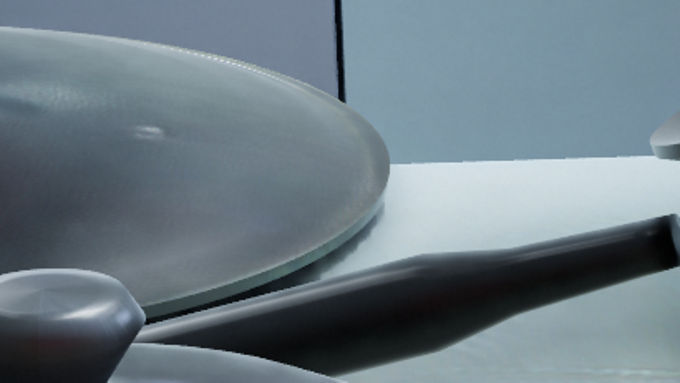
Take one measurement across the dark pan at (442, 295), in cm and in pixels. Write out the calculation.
Real span ≈ 2.5 cm
Edge pixels: (402, 259), (426, 354)
Span in the image = sqrt((426 - 402)^2 + (354 - 259)^2) = 98 px
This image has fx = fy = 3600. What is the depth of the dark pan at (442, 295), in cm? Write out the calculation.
Distance from the camera = focal length * real span / span in the image = 3600 * 2.5 / 98 = 91.8 cm
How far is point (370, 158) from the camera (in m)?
1.161
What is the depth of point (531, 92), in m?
2.150
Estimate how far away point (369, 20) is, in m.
2.147
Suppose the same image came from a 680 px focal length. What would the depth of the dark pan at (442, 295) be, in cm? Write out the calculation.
Distance from the camera = focal length * real span / span in the image = 680 * 2.5 / 98 = 17.3 cm
